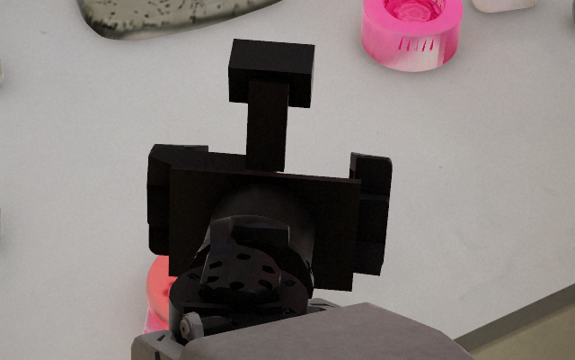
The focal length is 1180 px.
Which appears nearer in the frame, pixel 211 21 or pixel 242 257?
pixel 242 257

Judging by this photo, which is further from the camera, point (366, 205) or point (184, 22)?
point (184, 22)

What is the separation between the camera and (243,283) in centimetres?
50.5

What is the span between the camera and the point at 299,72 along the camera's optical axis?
590 mm

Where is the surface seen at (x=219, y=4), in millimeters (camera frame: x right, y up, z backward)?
(-53, 137, -922)

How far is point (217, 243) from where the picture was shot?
535 millimetres

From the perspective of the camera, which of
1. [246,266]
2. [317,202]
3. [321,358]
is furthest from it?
[317,202]

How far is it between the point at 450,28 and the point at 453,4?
0.028m

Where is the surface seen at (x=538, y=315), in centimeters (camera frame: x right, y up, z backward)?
(16.3, -8.8, -76.5)

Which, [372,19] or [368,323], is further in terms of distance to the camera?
[372,19]

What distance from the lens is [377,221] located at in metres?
0.657

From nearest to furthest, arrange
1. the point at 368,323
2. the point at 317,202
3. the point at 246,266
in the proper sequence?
the point at 368,323 < the point at 246,266 < the point at 317,202

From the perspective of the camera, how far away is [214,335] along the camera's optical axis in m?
0.467

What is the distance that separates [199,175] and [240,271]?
0.412 feet

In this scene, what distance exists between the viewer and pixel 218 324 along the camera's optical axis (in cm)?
48.8

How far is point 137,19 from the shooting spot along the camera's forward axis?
90.6cm

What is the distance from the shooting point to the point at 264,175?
62.7cm

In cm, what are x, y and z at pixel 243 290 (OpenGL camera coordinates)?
(-1.8, -4.7, -50.0)

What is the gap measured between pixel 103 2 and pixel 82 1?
0.067 ft

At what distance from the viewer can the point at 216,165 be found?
64.5 cm

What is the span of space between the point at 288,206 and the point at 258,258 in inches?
3.49

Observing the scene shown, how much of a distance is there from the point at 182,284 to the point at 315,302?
0.062 metres

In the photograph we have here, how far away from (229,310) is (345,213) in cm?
14.9
